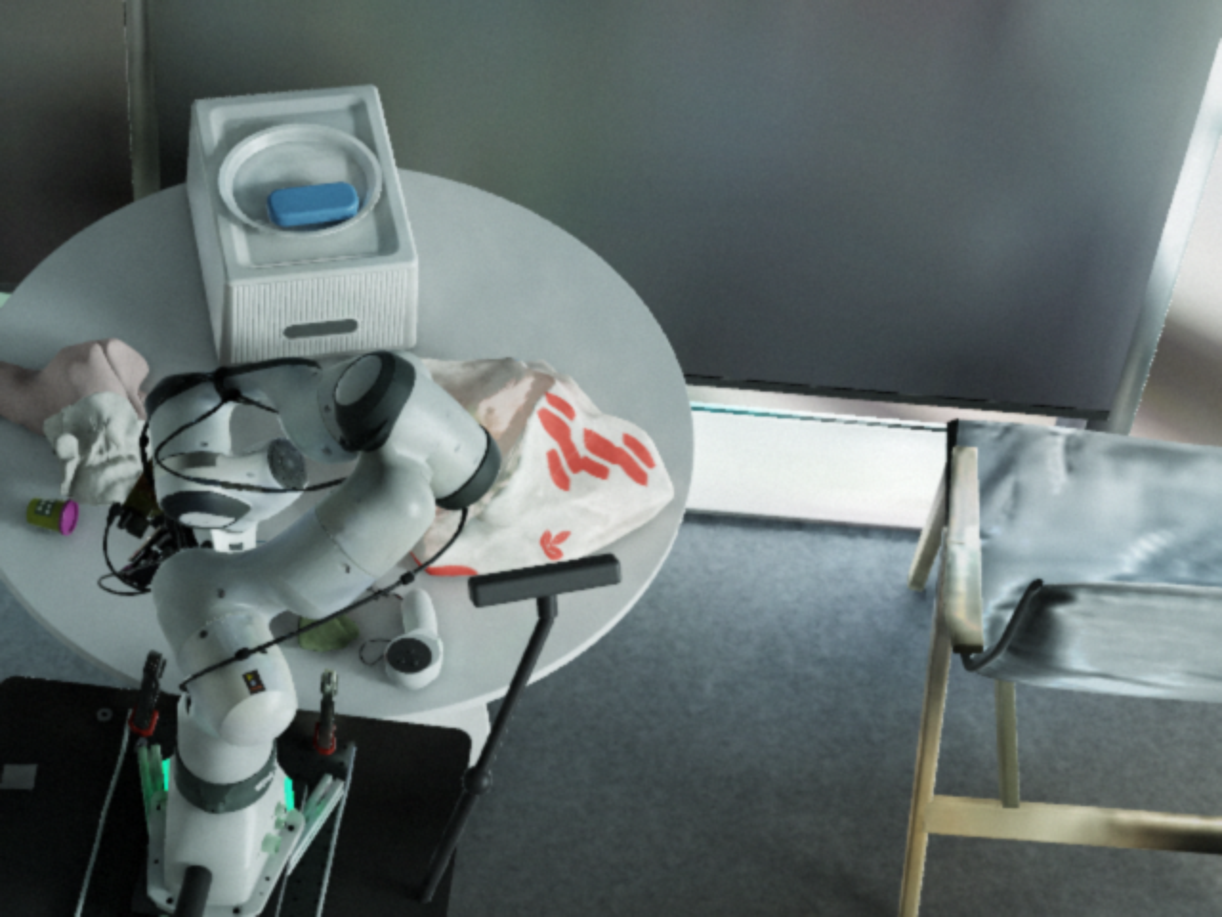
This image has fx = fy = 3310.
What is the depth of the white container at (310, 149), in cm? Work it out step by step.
Actual span ≈ 22.5 cm
Edges: (220, 180), (381, 180)
Apparent span = 381 − 220 = 161 px
Depth = focal length × actual span ÷ apparent span = 3310 × 22.5 ÷ 161 = 462.6 cm
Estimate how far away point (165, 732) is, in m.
4.122
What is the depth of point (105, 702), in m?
4.157
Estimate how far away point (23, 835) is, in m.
4.017
